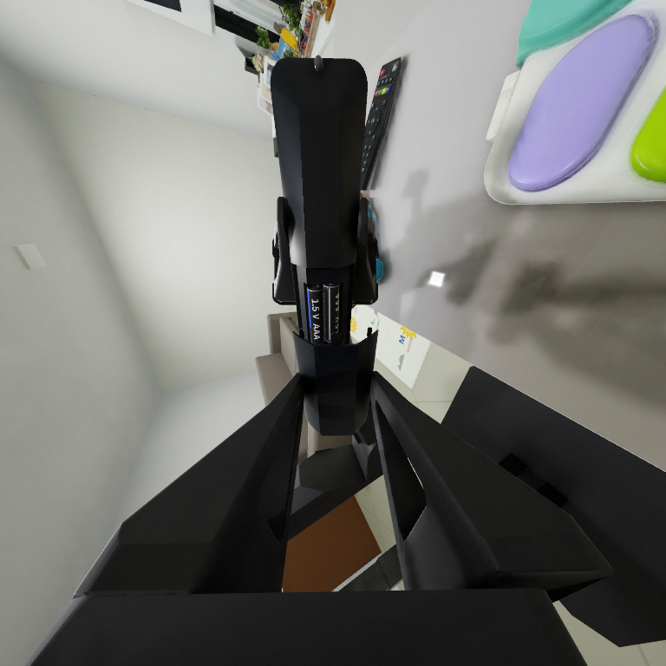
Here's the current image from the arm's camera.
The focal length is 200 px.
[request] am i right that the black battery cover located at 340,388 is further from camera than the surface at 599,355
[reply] no
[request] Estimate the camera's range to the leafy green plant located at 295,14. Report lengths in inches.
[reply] 38.7 inches
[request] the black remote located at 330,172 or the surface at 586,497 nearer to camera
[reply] the black remote located at 330,172
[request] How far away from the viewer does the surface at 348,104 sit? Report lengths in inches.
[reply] 3.2 inches
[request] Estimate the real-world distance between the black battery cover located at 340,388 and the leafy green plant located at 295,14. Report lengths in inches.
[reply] 73.2 inches
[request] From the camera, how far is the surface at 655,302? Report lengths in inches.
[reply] 5.0 inches
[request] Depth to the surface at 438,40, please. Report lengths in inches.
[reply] 8.5 inches
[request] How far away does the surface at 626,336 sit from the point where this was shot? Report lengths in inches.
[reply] 5.4 inches
